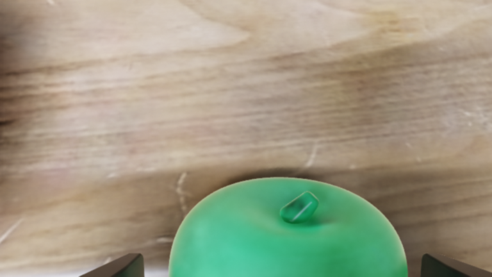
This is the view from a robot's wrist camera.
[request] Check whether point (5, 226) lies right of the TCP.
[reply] no
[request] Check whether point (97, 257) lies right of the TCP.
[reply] no
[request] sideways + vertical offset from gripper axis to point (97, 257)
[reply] left by 72mm and down by 12mm
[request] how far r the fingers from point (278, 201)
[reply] 21mm
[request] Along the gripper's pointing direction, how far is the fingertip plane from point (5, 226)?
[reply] 31mm
